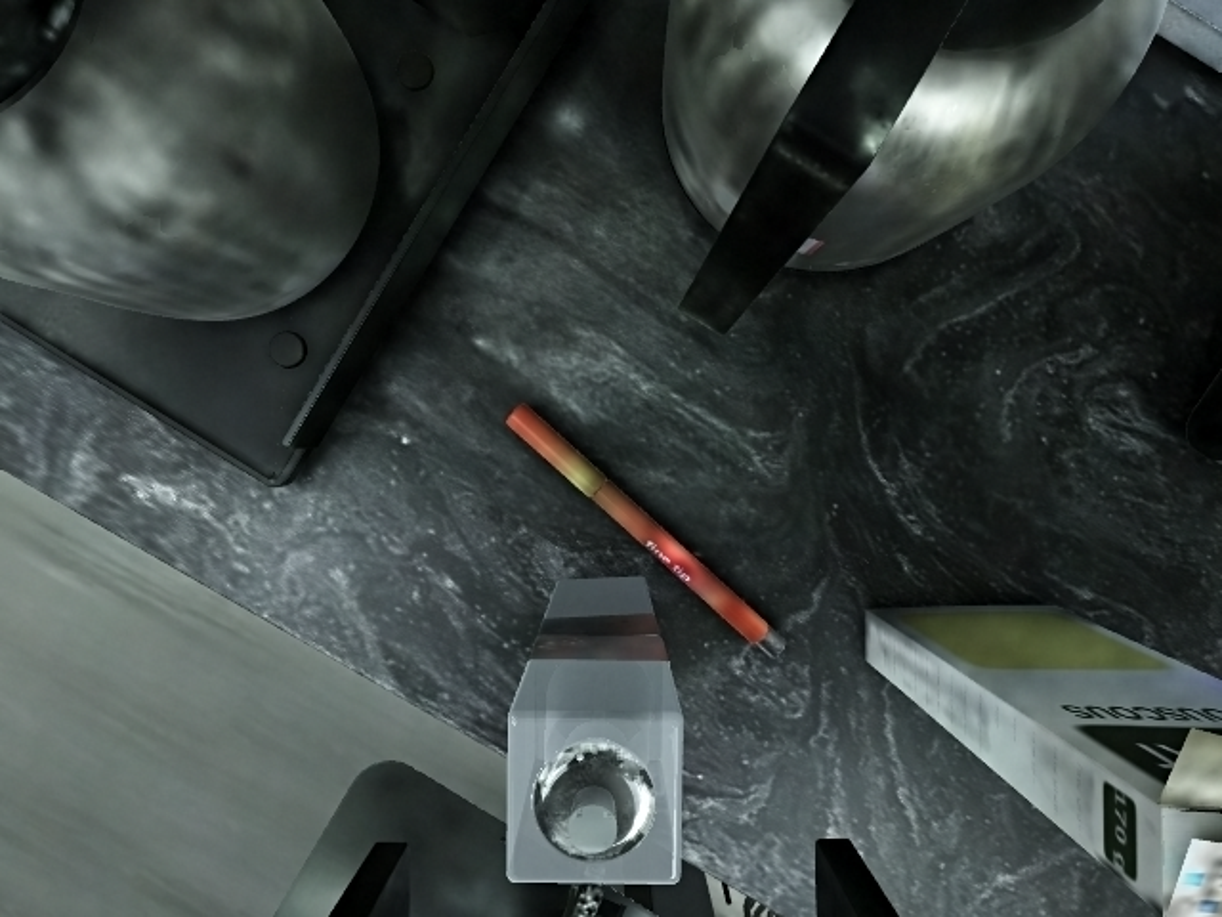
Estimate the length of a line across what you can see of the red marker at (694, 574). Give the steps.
Real size ≈ 11.9 cm
Endpoints: (600, 489), (780, 652)
Size in the image = √((780 - 600)² + (652 - 489)²) = 243 px
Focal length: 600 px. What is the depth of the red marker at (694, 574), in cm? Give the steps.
Distance from the camera = focal length · real size / size in the image = 600 · 11.9 / 243 = 29.4 cm
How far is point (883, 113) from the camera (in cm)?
13.7
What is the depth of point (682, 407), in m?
0.301
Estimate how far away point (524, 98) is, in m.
0.286
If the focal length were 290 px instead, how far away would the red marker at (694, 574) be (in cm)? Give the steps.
Distance from the camera = focal length · real size / size in the image = 290 · 11.9 / 243 = 14.2 cm
